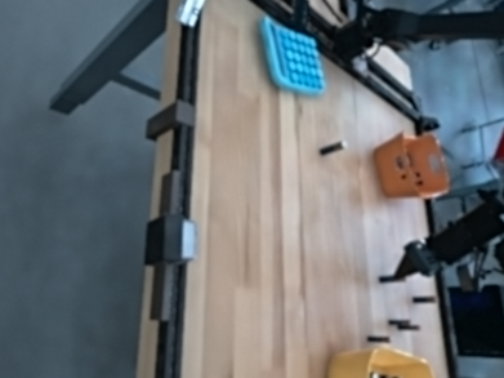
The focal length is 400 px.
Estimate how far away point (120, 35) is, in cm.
89.3
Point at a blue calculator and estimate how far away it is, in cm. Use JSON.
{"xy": [289, 58], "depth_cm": 66.8}
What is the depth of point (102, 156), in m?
1.30
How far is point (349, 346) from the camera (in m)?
0.64
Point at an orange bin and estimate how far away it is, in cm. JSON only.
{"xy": [424, 146], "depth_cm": 94.8}
